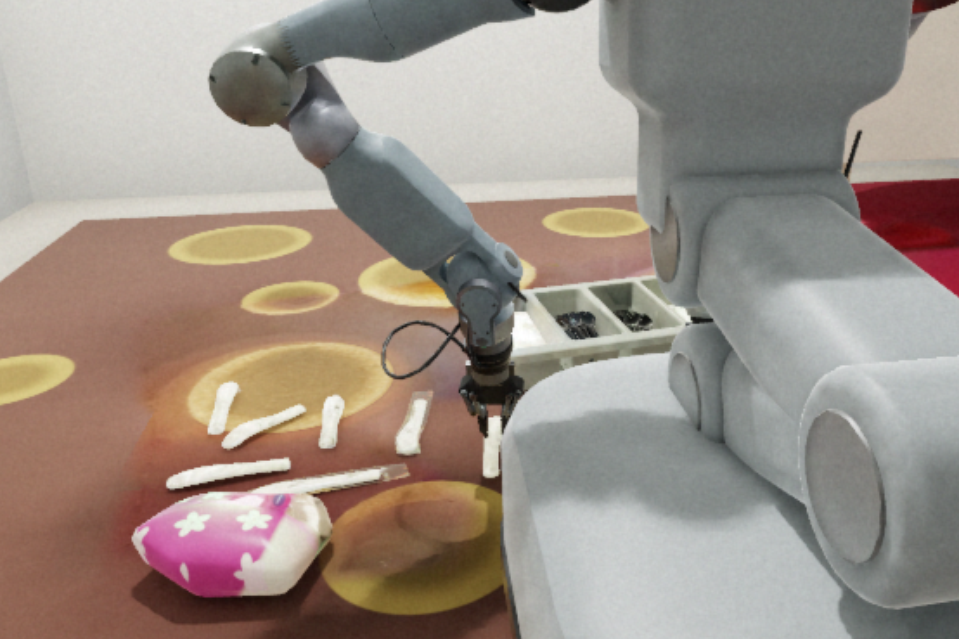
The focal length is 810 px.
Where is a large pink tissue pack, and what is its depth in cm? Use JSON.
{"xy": [267, 546], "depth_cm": 95.0}
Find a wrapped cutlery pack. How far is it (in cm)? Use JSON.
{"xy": [288, 485], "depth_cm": 115.0}
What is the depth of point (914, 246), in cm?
228.4
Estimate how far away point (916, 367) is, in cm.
52.2
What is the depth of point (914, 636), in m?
0.557
